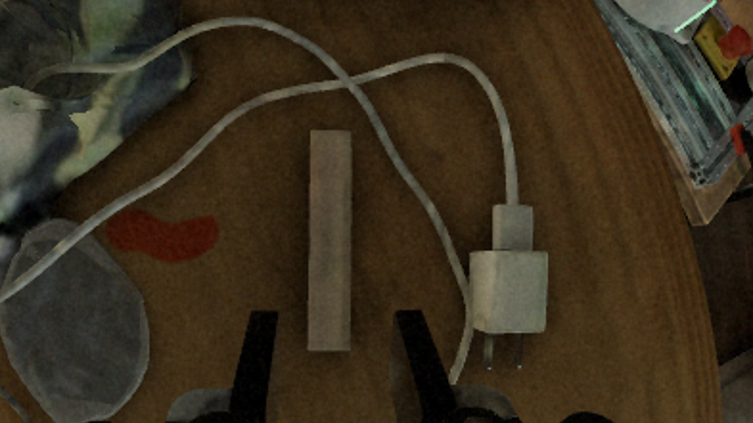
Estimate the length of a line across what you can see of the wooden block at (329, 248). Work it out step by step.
Physical size: about 7.4 cm
Edge pixels: (329, 130), (329, 350)
Size in pixels = 350 - 130 = 220 px
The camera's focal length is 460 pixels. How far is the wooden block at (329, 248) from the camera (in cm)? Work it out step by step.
Distance from the camera = focal length * physical size / size in pixels = 460 * 7.4 / 220 = 15.5 cm
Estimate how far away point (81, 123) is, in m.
0.158
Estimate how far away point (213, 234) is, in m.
0.177
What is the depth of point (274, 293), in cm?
17.5
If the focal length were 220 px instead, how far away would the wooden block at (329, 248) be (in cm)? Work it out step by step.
Distance from the camera = focal length * physical size / size in pixels = 220 * 7.4 / 220 = 7.4 cm
